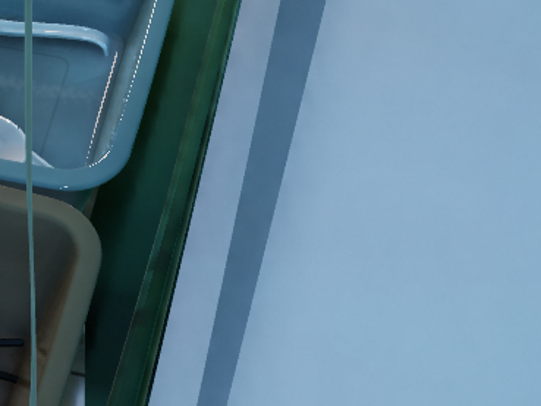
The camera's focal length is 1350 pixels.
(1) Tell me the distance from the viewpoint to pixel column 16, row 134. Report lengths in millimetres.
Solution: 798
(2) Compared with pixel column 442, row 397, is pixel column 252, row 68 farther from the camera? Return a boolean.
Solution: true
(3) In the actual world, pixel column 442, row 397 is how far from pixel column 480, row 126, in millimetres?
Solution: 207
(4) Along the viewing direction, how far away is pixel column 200, row 321, in millimetres?
Solution: 778
(5) Let me know the depth of pixel column 480, row 126. Report lengths in millimetres.
Solution: 895
